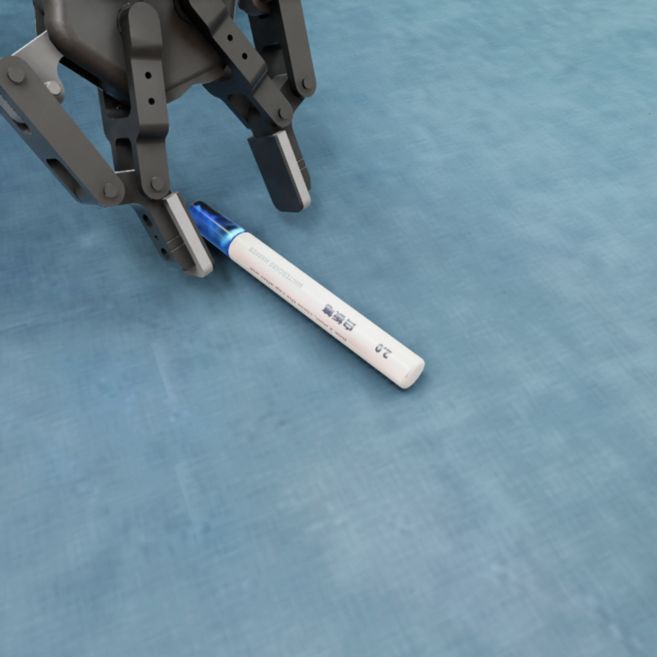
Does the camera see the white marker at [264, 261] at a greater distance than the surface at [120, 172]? Yes
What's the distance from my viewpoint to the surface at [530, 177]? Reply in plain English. Roughly 36 centimetres from the viewpoint.
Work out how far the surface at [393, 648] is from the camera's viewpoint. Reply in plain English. Looks like 21 centimetres.
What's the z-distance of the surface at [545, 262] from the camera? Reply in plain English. Depth: 32 centimetres.
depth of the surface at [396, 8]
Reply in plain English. Around 48 centimetres.
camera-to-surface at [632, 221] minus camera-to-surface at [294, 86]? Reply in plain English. The surface at [632, 221] sits 5 centimetres further back.
